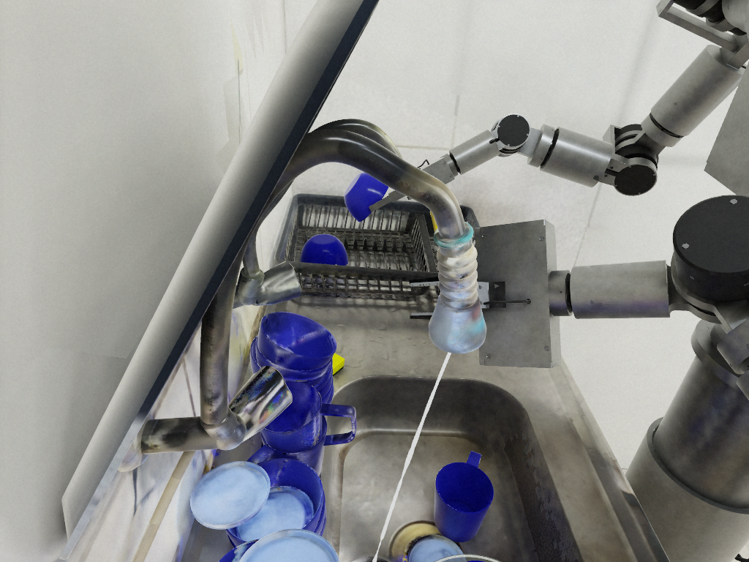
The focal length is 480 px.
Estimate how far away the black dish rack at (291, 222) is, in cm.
99.8
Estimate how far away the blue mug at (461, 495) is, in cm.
66.2
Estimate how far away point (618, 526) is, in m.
0.599
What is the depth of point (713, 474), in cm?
58.7
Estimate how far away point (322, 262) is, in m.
1.005
